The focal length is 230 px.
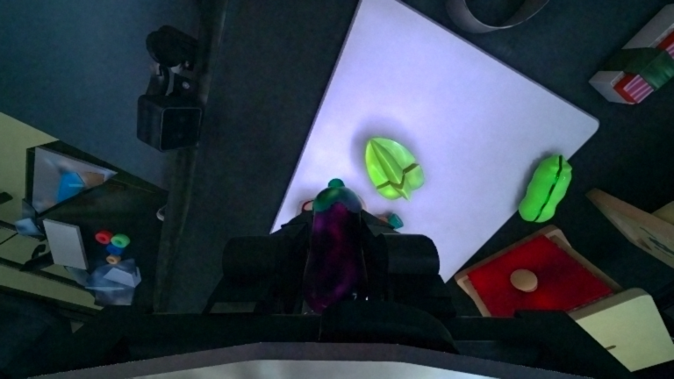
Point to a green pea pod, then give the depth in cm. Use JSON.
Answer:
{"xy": [558, 187], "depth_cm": 24.4}

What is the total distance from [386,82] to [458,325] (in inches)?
8.37

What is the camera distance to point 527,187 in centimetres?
26.8

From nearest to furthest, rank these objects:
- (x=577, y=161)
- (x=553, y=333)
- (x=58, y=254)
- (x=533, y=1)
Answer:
(x=553, y=333)
(x=533, y=1)
(x=577, y=161)
(x=58, y=254)

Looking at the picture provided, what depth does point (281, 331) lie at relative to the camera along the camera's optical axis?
67 mm

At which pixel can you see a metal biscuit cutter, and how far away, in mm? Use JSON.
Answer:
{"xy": [525, 12], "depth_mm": 189}

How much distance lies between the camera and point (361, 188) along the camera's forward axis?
279 mm

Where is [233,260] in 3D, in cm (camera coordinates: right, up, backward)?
(-3.9, -2.7, -8.6)

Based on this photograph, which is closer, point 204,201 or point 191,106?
point 191,106

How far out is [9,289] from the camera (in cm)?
38.6

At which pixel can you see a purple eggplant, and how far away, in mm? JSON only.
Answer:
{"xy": [340, 246], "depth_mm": 121}

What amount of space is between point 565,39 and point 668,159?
0.680ft

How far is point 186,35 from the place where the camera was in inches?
9.57

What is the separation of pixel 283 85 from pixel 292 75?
13 mm

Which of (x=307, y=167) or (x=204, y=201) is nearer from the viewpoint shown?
(x=307, y=167)

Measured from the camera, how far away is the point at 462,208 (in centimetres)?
29.1

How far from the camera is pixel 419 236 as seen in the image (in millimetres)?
92

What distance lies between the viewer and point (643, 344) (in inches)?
9.82

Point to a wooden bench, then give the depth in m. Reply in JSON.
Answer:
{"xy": [656, 240], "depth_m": 0.239}

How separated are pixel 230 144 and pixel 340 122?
0.426 feet

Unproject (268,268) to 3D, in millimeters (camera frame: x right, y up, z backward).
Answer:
(-26, -30, -86)
